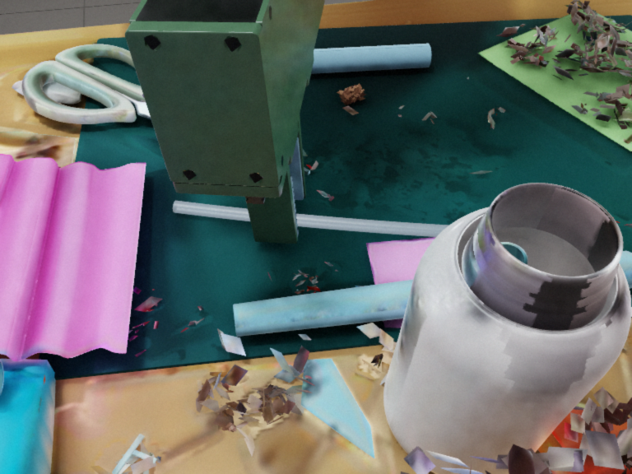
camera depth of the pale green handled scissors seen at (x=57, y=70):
17.1 inches
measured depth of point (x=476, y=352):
7.8 inches
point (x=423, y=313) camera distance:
8.5 inches
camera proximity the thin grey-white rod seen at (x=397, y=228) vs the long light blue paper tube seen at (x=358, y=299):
The long light blue paper tube
